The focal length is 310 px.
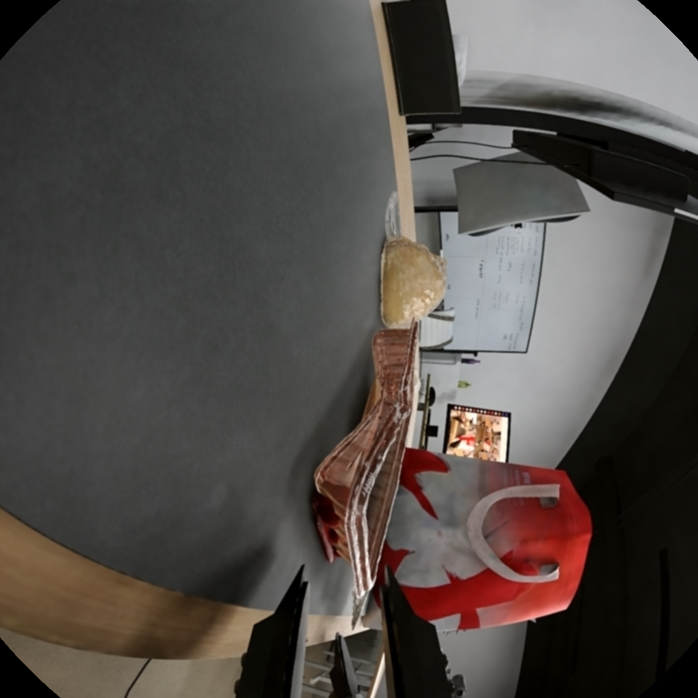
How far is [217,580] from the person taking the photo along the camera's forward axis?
0.066 metres

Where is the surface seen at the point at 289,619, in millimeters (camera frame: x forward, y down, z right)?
(66, 79, -17)

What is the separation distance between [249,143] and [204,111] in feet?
0.067

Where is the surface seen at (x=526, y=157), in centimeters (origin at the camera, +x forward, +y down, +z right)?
(127.6, -104.0, 96.2)

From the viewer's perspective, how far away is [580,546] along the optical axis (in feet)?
0.832

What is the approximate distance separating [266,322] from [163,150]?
2.27 inches

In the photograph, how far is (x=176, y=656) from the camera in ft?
0.148

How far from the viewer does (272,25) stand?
0.065 m

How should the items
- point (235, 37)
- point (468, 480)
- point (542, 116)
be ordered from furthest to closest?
point (542, 116) → point (468, 480) → point (235, 37)

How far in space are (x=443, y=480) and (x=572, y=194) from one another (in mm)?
1467

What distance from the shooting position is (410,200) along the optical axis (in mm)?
513

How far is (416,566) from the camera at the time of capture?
328mm

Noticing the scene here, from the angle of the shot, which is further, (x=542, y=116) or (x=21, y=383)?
(x=542, y=116)

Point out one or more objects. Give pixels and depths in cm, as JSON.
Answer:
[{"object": "tied clear plastic bag", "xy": [414, 266], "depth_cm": 25.2}, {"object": "clear plastic takeout box", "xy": [374, 476], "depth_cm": 12.2}, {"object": "black tissue box", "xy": [413, 41], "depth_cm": 29.0}]

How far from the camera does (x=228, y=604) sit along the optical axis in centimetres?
7.2

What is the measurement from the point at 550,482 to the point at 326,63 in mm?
531

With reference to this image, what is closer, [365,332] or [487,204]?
[365,332]

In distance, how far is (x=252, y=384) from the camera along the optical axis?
0.087 metres
